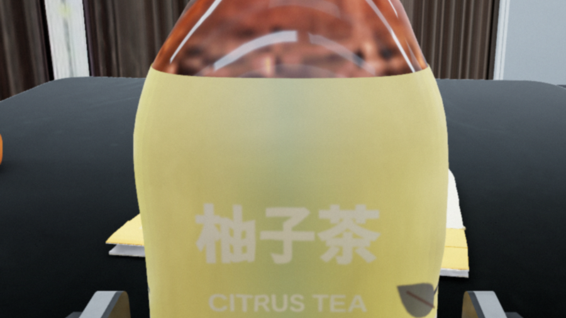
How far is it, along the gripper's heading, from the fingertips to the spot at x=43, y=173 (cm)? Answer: 32.5 cm
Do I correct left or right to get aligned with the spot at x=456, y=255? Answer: Right
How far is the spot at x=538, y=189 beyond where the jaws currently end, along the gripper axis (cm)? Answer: 29.4 cm
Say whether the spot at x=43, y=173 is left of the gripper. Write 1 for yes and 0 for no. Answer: 1
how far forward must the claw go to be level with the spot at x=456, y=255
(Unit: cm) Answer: 17.3 cm
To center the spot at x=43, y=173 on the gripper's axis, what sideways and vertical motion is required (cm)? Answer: 22.1 cm left, 9.0 cm down
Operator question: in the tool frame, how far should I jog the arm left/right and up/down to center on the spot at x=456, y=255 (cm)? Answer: 8.4 cm right, 8.0 cm down
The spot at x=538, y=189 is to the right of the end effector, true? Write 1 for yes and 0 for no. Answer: 1
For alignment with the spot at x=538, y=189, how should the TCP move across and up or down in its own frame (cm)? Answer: 17.4 cm right, 9.1 cm down
